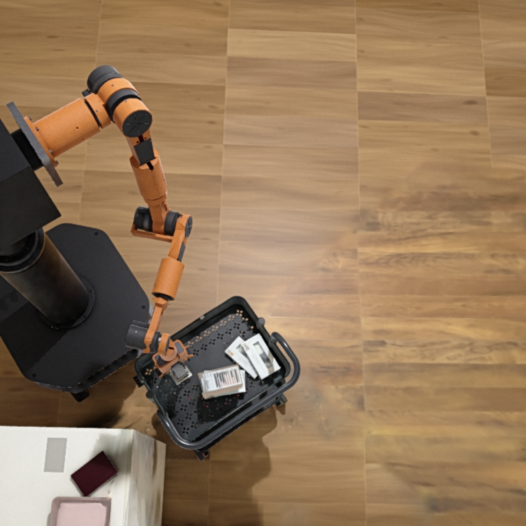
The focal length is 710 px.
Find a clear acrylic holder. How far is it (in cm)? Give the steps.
Position in the image: (218, 381)
Edge pixels: (200, 385), (241, 376)
Size in pixels = sqrt((241 - 200)^2 + (385 - 376)^2) = 42 px
Real size ≈ 11.1 cm
Distance from the camera = focal length * real size / size in pixels = 710 * 11.1 / 42 = 187.6 cm
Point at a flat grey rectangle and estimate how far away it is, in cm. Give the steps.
Position in the image: (57, 459)
Edge pixels: (53, 472), (57, 437)
Size in pixels = sqrt((57 - 53)^2 + (472 - 437)^2) = 35 px
Real size ≈ 9.1 cm
Distance from the camera = focal length * real size / size in pixels = 710 * 9.1 / 35 = 184.6 cm
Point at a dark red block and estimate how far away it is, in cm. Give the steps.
Position in the image: (100, 473)
Edge pixels: (78, 486), (110, 461)
Size in pixels = sqrt((110 - 78)^2 + (486 - 461)^2) = 41 px
Real size ≈ 10.5 cm
Distance from the camera = focal length * real size / size in pixels = 710 * 10.5 / 41 = 181.8 cm
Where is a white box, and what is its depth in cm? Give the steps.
Position in the image: (264, 355)
Edge pixels: (249, 339), (270, 374)
Size in pixels = sqrt((270 - 249)^2 + (374 - 339)^2) = 41 px
Real size ≈ 11.9 cm
Distance from the camera = focal length * real size / size in pixels = 710 * 11.9 / 41 = 206.1 cm
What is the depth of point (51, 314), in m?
2.199
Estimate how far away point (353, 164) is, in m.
2.984
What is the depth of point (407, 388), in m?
2.711
